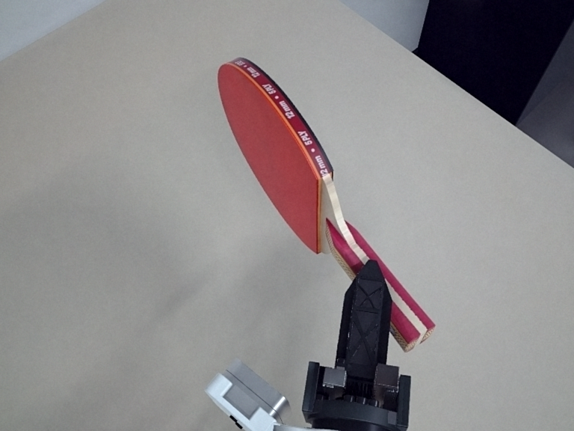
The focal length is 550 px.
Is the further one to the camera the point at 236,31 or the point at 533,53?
the point at 533,53

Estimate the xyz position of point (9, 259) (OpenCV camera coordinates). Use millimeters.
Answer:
(-296, 47, 583)

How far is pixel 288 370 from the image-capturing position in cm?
52.1

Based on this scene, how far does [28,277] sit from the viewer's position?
0.57 m

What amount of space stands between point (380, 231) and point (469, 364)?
0.16 meters

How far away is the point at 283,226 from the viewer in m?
0.59

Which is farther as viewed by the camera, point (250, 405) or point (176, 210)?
point (176, 210)

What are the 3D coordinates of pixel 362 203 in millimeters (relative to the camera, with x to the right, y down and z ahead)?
(84, -14, 605)

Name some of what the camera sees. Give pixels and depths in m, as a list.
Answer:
- red table tennis paddle [287,185]: 0.415 m

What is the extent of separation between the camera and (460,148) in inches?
25.03

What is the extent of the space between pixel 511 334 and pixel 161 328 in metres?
0.34

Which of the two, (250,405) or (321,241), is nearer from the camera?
(250,405)

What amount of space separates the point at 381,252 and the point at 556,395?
20.8 centimetres

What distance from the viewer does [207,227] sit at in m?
0.60

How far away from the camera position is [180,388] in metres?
0.52

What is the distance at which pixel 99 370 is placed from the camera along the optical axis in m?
0.53

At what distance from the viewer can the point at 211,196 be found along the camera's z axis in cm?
61.4

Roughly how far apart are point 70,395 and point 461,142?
49.7 cm
